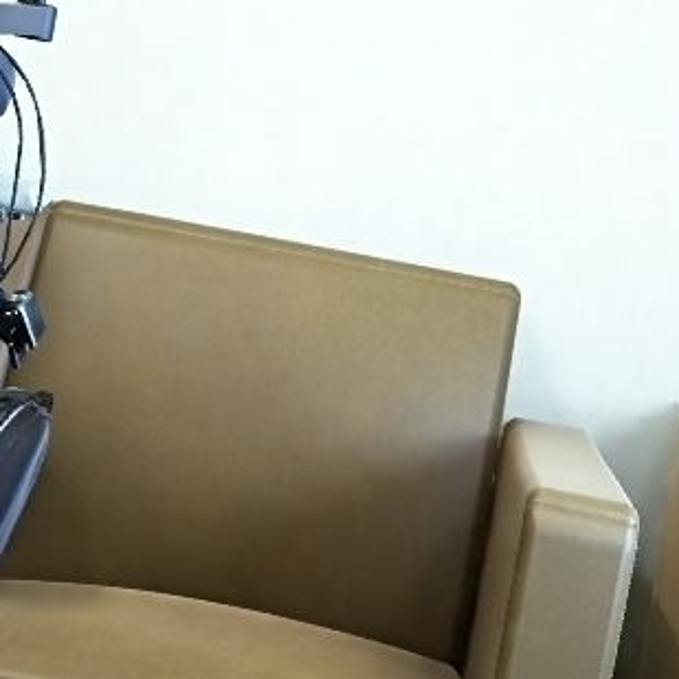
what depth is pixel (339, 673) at about 6.7 feet
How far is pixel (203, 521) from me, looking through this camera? about 7.9 feet
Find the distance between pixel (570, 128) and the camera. about 8.5 feet
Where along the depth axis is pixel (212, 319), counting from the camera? about 8.0 feet
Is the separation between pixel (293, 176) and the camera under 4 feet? no
